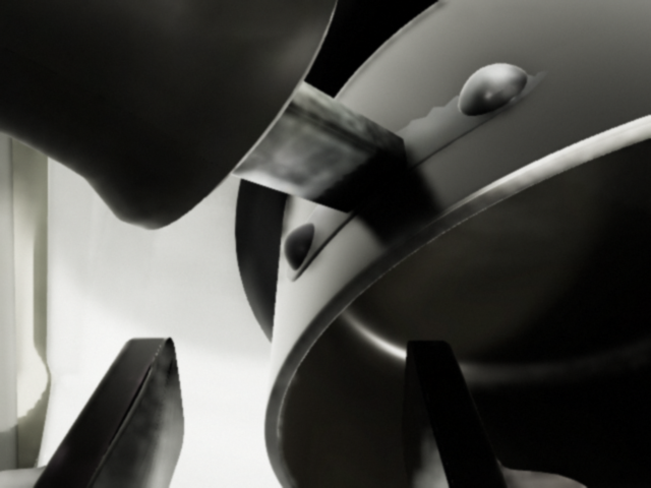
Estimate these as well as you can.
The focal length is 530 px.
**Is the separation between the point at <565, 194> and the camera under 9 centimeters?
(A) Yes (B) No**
(B)

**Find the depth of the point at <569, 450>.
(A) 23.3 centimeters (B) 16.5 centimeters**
(B)

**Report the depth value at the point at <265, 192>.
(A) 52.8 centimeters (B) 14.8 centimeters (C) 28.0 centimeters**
(B)

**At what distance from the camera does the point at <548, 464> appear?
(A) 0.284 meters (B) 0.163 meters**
(B)

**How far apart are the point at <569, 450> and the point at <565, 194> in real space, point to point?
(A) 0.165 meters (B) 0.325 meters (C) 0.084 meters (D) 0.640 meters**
(C)

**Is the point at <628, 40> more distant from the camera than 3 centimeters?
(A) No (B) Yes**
(B)

